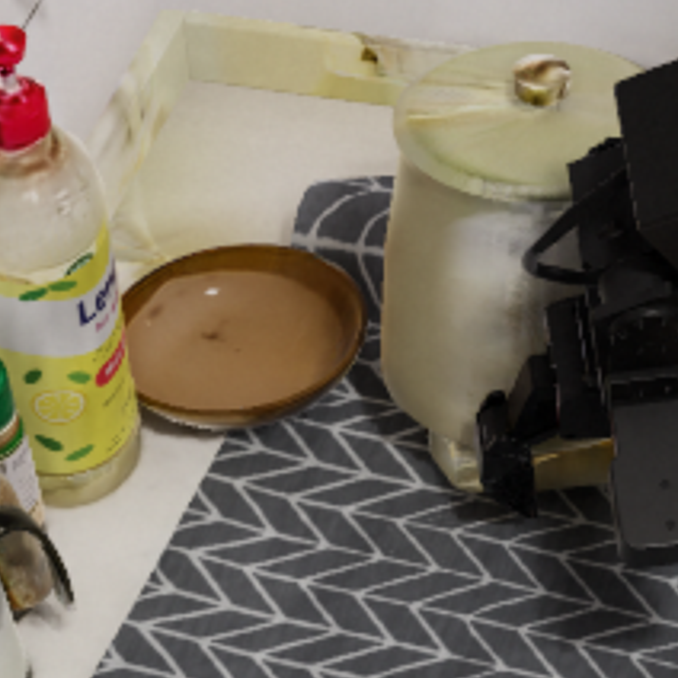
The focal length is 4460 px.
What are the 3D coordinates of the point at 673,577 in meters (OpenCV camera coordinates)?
(0.166, 0.118, 2.215)

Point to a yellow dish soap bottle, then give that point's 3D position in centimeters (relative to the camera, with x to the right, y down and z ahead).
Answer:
(62, 292), at (-13.6, -2.3, 220.1)

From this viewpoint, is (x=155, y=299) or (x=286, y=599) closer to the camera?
(x=286, y=599)

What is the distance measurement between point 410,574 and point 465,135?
0.752ft

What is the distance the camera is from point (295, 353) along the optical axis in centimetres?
236.2

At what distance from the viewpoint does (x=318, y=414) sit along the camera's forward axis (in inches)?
91.63

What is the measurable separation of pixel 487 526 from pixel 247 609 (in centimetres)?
13.1

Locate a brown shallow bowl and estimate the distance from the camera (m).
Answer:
(263,324), 2.383 m

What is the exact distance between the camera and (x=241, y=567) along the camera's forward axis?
2244 mm

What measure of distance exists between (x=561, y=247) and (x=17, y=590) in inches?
12.69

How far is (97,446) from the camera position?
227.1 centimetres

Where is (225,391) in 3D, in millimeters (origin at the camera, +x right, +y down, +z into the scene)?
(-60, 28, 2345)

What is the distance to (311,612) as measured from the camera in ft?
7.272

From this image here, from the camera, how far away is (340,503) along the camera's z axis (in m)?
2.275

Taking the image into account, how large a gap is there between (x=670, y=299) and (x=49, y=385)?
1.244 ft

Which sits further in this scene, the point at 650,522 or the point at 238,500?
the point at 238,500

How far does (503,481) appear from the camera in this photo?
2.204 m

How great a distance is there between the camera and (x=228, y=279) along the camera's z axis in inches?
94.20
